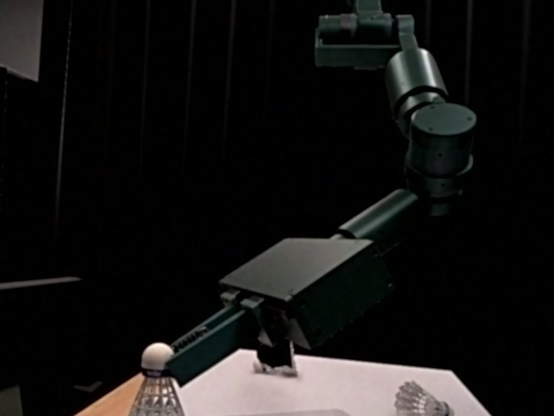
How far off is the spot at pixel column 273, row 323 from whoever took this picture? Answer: about 0.41 metres
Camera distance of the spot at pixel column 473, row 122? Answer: about 0.45 metres
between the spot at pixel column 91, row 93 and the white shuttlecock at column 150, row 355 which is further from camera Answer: the spot at pixel column 91, row 93
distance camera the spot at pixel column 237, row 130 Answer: about 1.97 metres
